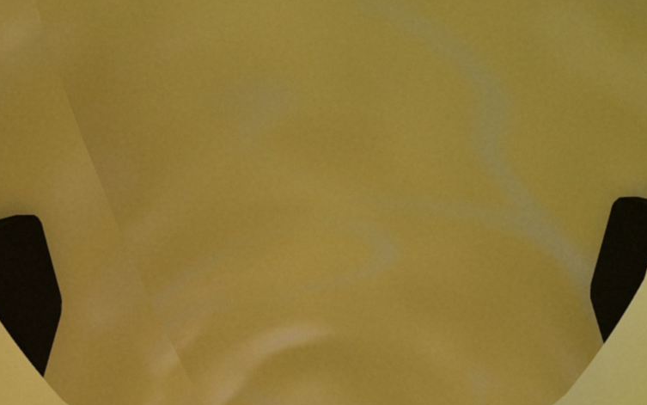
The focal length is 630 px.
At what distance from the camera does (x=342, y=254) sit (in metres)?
0.115

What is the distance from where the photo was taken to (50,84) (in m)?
0.069

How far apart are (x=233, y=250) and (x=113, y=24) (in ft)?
0.157

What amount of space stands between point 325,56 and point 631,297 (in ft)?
0.154

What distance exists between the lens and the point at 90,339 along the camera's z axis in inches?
3.63

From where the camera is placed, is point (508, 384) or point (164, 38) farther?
point (508, 384)

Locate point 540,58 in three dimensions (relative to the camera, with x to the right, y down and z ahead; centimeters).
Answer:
(2.5, -1.6, 7.2)

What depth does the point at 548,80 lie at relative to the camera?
0.073m

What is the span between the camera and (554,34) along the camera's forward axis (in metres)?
0.069

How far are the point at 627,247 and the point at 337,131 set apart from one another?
0.141ft

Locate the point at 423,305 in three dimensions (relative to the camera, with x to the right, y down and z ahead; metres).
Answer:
(0.018, 0.019, 0.116)

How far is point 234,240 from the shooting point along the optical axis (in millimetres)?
107

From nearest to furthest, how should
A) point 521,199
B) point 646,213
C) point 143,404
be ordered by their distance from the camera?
point 646,213, point 521,199, point 143,404

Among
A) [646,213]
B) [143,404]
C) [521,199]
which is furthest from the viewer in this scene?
[143,404]

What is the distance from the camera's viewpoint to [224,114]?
0.290 ft

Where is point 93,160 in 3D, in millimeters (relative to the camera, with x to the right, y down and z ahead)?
(-29, -5, 80)

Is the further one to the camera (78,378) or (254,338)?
(254,338)

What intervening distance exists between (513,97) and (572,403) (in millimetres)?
67

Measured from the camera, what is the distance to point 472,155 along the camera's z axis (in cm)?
8.9

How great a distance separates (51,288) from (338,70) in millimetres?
46

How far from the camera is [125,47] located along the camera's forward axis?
73 millimetres

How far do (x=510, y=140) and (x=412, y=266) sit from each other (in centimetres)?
3.6

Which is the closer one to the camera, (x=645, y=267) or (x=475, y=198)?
(x=645, y=267)
